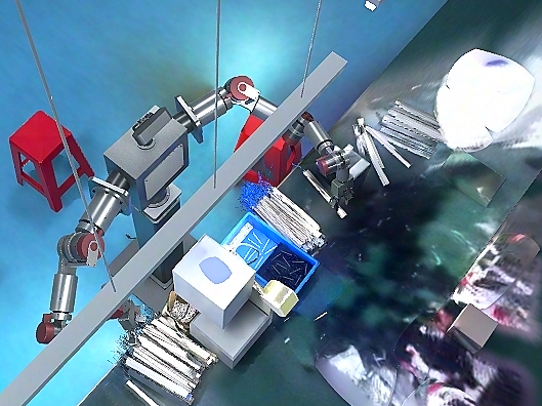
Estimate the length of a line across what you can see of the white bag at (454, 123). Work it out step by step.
True size ≈ 30.1 cm
Edge pixels: (434, 102), (479, 150)
Size in the image = √((479 − 434)² + (150 − 102)²) = 66 px
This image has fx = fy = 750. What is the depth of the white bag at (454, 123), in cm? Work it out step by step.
Depth = focal length × true size / size in the image = 750 × 30.1 / 66 = 342.0 cm
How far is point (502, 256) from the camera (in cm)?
309.7
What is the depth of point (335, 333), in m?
2.943
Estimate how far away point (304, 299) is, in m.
3.003
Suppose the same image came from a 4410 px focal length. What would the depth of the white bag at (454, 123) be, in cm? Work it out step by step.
Depth = focal length × true size / size in the image = 4410 × 30.1 / 66 = 2011.2 cm
